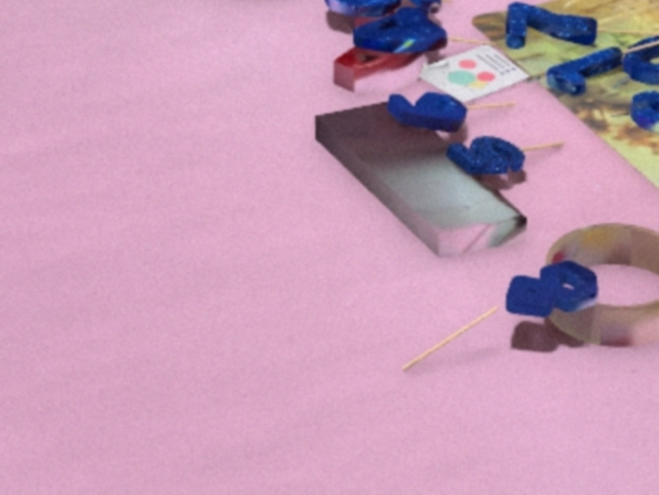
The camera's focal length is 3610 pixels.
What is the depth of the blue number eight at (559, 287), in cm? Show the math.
Actual span ≈ 5.6 cm
Edges: (506, 298), (596, 281)
Span in pixels = √((596 - 506)² + (298 - 281)²) = 92 px
Distance from the camera = focal length × actual span / span in pixels = 3610 × 5.6 / 92 = 219.7 cm
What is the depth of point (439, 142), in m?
2.29
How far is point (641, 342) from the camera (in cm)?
215.0
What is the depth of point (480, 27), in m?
2.44
